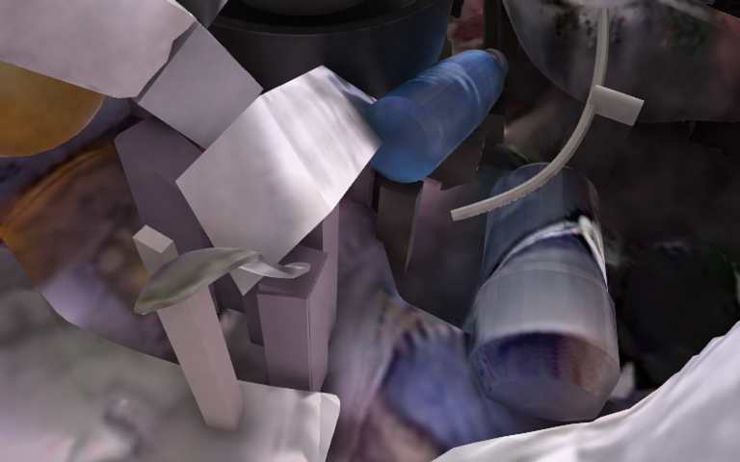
Please tell me the depth of point (x=563, y=79) as seen from the camera. Reply in plain English.
Answer: It's about 29.2 cm away.
Which of the blue bottle at (x=471, y=81) and the grey spoon at (x=196, y=269) is at the greater distance from the camera? Reply in plain English.
Answer: The blue bottle, I'd say.
Estimate the camera's range to the small grey bottle at (x=536, y=241). Reply in plain English.
Answer: About 24.2 cm from the camera.
i need the depth for point (x=487, y=256)
Reply in plain English.
Answer: It's about 25.8 cm away.
Give me the depth of point (x=248, y=304). Reply in plain English.
Answer: About 21.2 cm from the camera.
How far away does point (x=588, y=120) sit from the point where this was shot? Reply in plain English.
Answer: Point (x=588, y=120) sits about 24.3 cm away.
How far off is point (x=649, y=79) from whoever took this picture? Reply in plain English.
Answer: About 27.2 cm.
